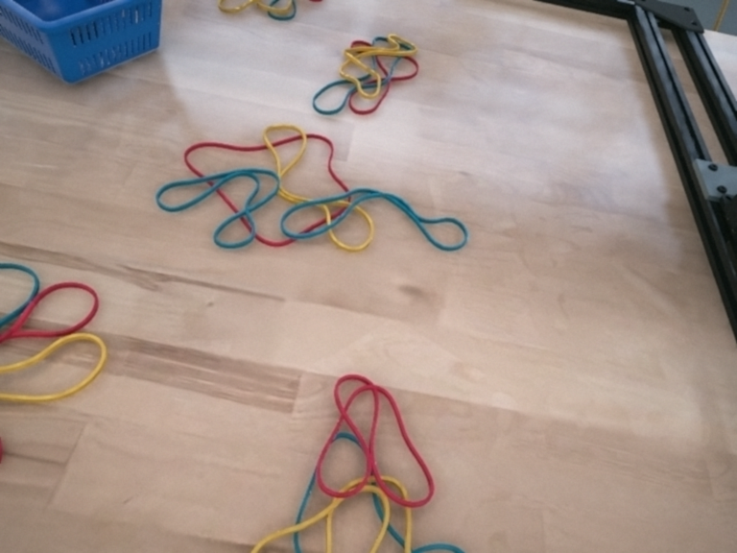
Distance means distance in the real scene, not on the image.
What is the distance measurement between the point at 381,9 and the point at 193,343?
440 mm

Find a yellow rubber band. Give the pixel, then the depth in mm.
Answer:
[330, 509], 268 mm

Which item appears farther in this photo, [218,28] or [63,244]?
[218,28]

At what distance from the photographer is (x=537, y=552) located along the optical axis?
10.92 inches

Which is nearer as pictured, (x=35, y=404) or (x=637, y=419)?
(x=35, y=404)

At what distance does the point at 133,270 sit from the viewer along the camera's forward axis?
1.130 ft

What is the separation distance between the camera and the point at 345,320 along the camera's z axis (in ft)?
1.133

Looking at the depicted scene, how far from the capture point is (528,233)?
418 millimetres

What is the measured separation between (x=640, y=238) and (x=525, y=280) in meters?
0.115

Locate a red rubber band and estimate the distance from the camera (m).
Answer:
[361,440], 0.291 m

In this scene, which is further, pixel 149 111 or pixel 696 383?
pixel 149 111

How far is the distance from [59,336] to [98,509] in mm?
100

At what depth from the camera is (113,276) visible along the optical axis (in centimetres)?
33.9

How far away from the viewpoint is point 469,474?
0.297 metres

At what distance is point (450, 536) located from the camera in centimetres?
27.6

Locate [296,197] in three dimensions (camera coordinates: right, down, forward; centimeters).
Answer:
(-5.1, -5.6, 39.5)

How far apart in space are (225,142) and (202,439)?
235 mm

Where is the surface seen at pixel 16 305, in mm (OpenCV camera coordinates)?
(-199, 17, 318)

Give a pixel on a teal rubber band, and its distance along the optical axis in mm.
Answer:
(325, 88), 489 mm

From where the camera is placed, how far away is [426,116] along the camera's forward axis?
49.0cm
